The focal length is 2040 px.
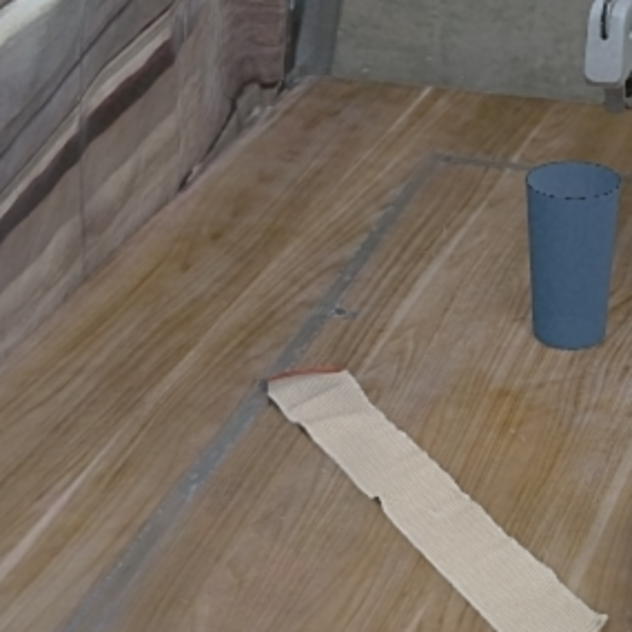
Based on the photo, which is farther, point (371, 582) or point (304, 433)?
point (304, 433)

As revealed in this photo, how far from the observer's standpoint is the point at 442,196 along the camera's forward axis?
7.704ft

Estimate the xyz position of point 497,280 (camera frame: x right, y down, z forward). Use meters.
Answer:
(0.191, -0.037, 2.151)

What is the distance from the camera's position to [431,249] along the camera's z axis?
2.22 metres

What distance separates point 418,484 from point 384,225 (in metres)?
0.55

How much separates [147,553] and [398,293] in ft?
1.72

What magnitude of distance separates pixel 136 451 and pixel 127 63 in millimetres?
508

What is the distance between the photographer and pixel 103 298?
84.23 inches

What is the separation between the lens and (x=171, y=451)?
1.86 metres

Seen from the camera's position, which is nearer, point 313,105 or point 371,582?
point 371,582

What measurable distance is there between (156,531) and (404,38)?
1.09m

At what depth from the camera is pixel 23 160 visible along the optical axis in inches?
76.33

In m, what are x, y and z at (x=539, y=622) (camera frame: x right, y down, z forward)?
(0.175, 0.239, 1.613)

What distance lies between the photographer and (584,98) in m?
2.60

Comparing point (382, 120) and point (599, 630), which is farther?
point (382, 120)

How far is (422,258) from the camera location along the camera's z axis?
2204 mm

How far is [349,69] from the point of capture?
2708mm
